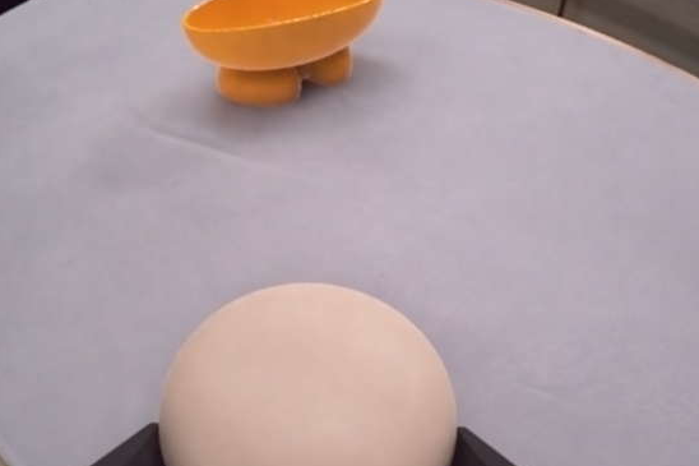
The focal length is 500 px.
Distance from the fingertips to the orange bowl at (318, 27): 20.9 cm.
